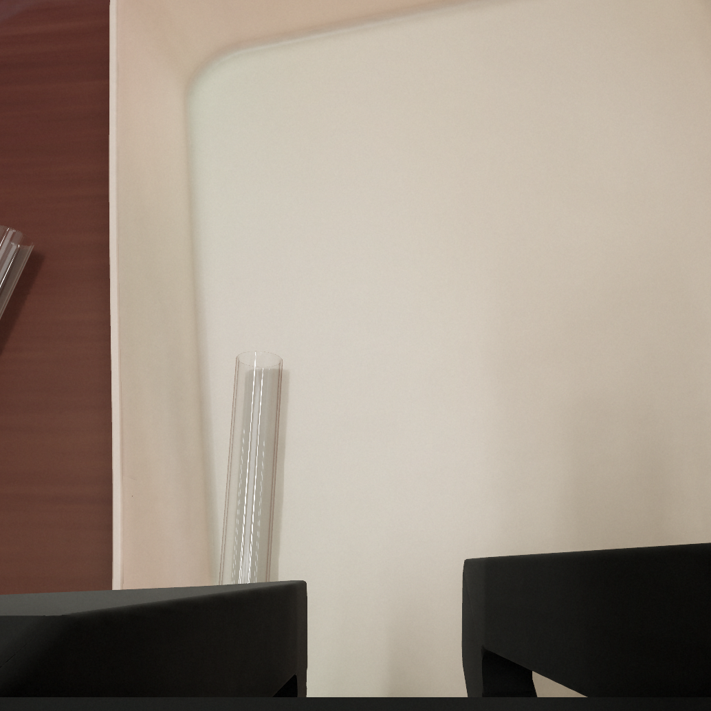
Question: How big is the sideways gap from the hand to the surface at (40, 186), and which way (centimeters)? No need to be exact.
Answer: left: 10

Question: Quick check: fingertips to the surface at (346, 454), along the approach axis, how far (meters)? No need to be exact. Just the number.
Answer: 0.08

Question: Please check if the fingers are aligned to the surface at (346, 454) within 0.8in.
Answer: Yes.

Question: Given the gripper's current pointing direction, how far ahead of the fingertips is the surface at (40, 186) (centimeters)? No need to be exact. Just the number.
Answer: 13

